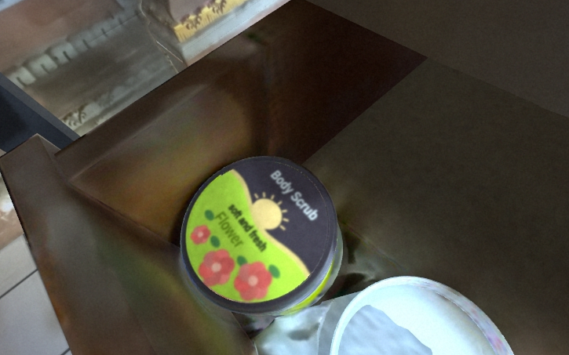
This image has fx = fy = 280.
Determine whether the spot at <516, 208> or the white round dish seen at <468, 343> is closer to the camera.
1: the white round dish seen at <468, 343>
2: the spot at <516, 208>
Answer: 1
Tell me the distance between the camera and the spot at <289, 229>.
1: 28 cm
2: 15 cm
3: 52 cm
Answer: 2
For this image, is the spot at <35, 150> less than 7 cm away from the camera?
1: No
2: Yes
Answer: 1
